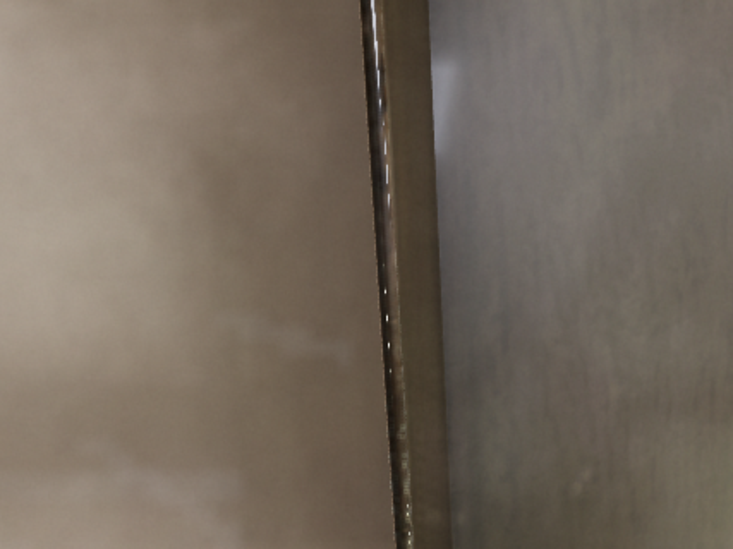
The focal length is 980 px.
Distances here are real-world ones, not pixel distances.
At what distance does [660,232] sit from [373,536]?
12.5cm

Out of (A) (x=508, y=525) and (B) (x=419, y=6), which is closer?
(B) (x=419, y=6)

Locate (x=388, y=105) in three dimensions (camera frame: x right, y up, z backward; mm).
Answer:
(3, 21, -120)

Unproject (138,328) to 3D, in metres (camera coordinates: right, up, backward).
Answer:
(-0.051, -0.012, -0.220)

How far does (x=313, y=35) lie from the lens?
8.49 inches

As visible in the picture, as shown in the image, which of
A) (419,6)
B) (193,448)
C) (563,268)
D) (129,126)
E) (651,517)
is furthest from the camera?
(193,448)

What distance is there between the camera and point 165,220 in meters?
0.22

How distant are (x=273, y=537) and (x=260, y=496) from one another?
0.041ft

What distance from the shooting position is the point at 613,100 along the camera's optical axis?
15.9cm

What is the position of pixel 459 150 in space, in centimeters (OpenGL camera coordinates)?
(1.4, 1.9, -15.2)

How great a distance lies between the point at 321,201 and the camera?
227 millimetres

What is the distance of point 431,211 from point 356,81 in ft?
0.27

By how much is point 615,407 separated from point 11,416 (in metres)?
0.13

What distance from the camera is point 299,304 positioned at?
0.23 m

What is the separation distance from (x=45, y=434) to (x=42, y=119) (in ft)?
0.23

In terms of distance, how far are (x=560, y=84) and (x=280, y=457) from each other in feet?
0.41

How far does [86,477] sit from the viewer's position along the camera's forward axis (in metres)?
0.23

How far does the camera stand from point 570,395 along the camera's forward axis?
6.77 inches

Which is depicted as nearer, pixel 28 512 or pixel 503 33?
pixel 503 33

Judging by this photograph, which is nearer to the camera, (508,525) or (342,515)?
(508,525)

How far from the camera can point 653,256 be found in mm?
170

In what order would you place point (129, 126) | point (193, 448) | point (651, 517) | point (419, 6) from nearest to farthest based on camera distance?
point (419, 6) < point (651, 517) < point (129, 126) < point (193, 448)

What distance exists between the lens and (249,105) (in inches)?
8.47
